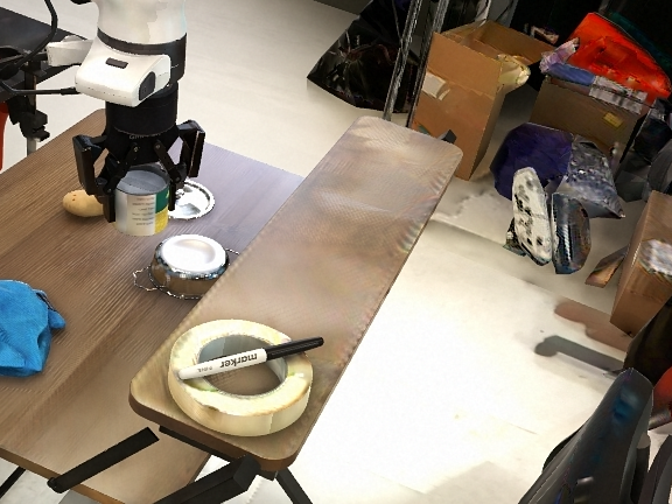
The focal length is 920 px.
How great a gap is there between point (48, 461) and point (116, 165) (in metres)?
0.327

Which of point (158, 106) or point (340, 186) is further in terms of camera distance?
point (340, 186)

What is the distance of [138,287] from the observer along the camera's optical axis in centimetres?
105.9

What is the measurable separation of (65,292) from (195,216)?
0.222m

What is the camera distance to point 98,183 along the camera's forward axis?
38.88 inches

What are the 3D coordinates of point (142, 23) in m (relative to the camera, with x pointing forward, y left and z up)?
(0.879, 0.185, 0.218)

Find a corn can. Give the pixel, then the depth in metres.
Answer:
(154, 207), 1.015 metres

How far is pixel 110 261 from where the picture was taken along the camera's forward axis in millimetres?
1087

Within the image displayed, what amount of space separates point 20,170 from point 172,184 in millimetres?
286

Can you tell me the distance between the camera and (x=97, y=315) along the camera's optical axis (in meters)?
1.007

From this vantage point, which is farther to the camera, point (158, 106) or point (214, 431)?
point (158, 106)

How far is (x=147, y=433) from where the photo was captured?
0.748m

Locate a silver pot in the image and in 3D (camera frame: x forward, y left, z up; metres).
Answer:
(190, 265), at (1.061, 0.168, -0.015)

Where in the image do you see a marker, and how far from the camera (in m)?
(242,361), 0.757 m

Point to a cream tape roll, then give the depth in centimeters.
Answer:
(261, 421), 73.0 centimeters

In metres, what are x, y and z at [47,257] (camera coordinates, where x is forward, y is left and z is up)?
(1.072, 0.338, -0.006)

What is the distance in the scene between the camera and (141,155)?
0.994m

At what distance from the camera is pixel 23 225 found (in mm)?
1112

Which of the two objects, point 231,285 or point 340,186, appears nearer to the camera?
point 231,285

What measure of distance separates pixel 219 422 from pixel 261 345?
94mm

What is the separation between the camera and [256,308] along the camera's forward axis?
867 mm
